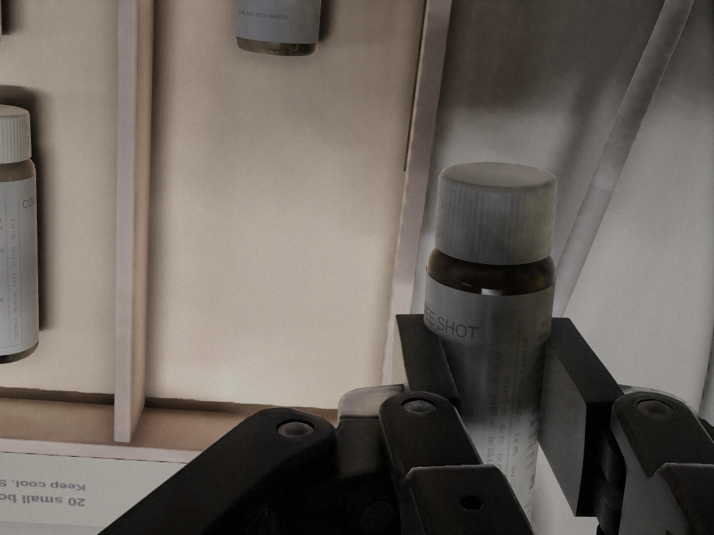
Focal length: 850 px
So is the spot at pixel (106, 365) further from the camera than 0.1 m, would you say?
yes

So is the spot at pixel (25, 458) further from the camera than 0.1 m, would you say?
yes

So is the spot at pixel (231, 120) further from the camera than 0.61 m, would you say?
no

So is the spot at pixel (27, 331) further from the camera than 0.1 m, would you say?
yes

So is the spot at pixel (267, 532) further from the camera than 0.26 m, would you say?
no

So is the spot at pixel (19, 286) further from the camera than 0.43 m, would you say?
no

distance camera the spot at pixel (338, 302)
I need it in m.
0.29 m

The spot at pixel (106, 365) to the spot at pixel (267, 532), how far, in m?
0.18 m

